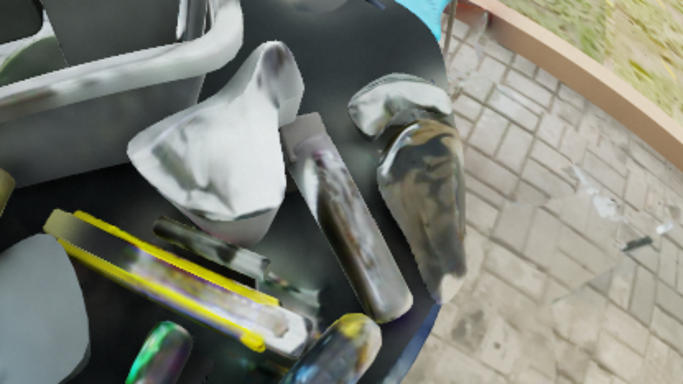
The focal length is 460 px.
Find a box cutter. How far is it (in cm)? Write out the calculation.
Location: (234, 300)
Opposite edges: (164, 308), (186, 258)
Apparent size = sqrt((186 - 164)**2 + (308 - 258)**2) = 55 px
Physical size ~ 2.7 cm
Depth = focal length * physical size / apparent size = 460 * 2.7 / 55 = 22.6 cm
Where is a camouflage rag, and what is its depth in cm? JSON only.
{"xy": [435, 226], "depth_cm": 26.3}
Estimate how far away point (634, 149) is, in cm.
142.9
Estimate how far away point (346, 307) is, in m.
0.27
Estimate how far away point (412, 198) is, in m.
0.27
